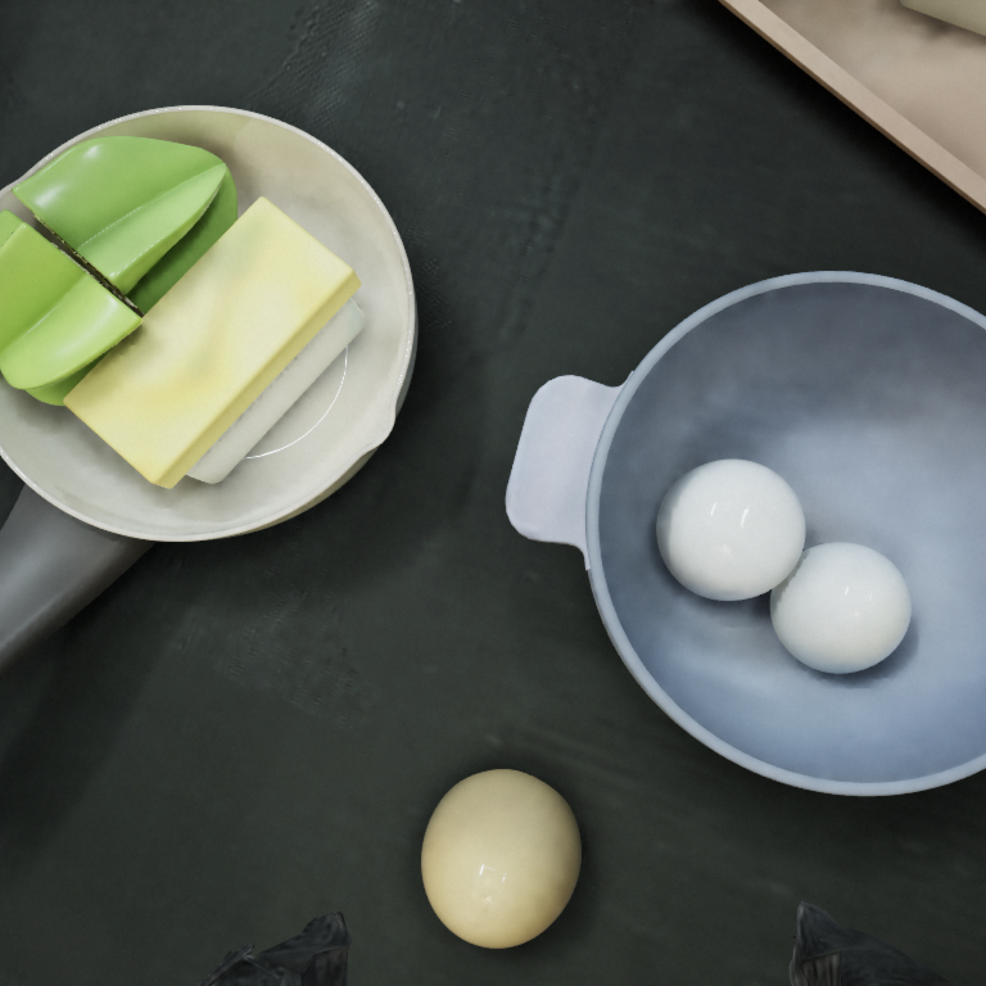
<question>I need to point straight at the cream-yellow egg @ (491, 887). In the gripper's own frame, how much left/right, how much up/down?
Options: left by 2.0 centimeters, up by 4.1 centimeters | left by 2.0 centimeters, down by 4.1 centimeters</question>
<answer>left by 2.0 centimeters, down by 4.1 centimeters</answer>
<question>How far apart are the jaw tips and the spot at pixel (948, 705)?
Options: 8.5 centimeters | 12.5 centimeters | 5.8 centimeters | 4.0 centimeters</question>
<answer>12.5 centimeters</answer>
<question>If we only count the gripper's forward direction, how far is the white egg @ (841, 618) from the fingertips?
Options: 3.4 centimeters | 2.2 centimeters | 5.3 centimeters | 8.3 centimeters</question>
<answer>8.3 centimeters</answer>
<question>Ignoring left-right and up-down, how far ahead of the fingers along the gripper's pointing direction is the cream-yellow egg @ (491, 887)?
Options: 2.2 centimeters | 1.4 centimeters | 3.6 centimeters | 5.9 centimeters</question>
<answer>5.9 centimeters</answer>
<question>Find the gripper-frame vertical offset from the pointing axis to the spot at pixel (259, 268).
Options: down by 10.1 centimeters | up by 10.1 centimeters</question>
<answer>up by 10.1 centimeters</answer>
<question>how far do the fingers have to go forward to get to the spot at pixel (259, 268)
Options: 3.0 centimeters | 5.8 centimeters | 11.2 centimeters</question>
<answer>11.2 centimeters</answer>
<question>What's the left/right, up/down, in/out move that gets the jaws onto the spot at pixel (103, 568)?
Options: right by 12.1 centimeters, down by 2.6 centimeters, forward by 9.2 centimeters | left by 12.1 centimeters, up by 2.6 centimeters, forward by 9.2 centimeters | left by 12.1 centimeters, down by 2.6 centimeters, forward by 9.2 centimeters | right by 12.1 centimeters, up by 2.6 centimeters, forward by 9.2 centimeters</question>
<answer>left by 12.1 centimeters, up by 2.6 centimeters, forward by 9.2 centimeters</answer>
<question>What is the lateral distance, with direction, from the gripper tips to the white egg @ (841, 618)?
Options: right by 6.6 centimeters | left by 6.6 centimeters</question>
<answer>right by 6.6 centimeters</answer>
